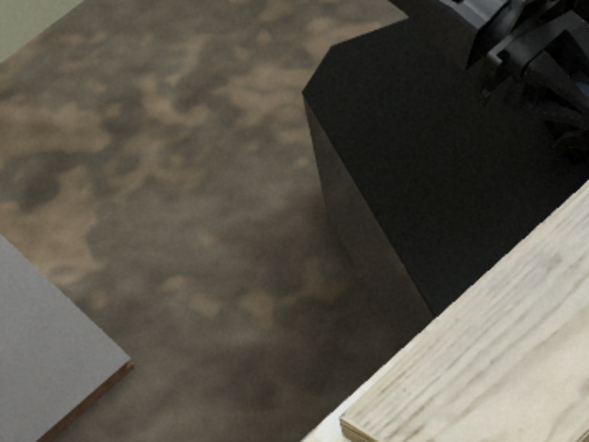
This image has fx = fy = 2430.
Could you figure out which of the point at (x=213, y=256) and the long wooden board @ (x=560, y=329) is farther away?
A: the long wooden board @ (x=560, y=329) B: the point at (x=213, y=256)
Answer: B
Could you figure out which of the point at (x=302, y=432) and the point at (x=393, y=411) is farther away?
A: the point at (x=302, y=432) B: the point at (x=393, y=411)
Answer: A
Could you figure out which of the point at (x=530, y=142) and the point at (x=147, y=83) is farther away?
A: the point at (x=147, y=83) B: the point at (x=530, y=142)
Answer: A
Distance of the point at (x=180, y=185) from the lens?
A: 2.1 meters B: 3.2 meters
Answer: B
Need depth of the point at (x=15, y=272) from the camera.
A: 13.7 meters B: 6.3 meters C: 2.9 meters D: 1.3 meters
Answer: C
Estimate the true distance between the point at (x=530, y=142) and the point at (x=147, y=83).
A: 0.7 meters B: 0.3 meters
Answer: A
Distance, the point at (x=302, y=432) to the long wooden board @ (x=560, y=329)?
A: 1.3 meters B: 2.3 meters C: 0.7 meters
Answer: A
